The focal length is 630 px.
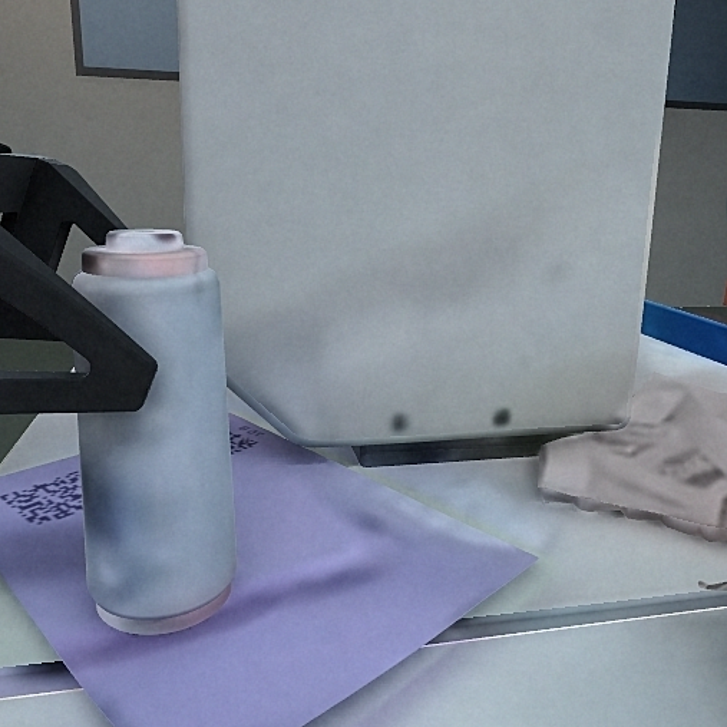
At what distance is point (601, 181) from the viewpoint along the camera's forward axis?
12.27 inches

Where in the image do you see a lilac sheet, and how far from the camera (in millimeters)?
[182, 707], 166 millimeters

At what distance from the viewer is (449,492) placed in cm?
29.9

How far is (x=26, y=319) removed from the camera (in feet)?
0.751

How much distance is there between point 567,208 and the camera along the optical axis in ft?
1.018

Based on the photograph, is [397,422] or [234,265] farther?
[397,422]

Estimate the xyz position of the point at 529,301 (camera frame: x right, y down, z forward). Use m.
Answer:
(0.082, -0.031, 0.315)

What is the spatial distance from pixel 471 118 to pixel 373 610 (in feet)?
0.709

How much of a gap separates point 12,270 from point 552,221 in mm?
244

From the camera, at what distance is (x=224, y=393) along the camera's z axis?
194mm

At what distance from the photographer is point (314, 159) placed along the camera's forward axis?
0.280 m

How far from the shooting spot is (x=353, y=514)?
0.884 ft

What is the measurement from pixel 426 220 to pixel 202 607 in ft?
0.626

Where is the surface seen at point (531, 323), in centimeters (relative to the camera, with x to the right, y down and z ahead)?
(8.4, -2.0, 31.8)

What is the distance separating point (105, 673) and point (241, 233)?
0.177m

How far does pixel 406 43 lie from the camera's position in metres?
0.279

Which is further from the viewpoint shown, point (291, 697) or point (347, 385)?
point (347, 385)

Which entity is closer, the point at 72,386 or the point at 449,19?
the point at 72,386
